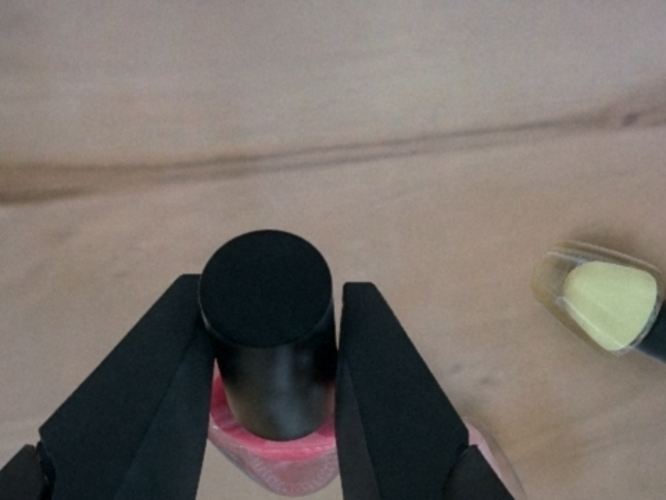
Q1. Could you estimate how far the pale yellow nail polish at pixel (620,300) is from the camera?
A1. 201 mm.

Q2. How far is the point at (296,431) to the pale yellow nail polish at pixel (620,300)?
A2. 119 mm.

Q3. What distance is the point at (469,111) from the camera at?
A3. 192 mm.

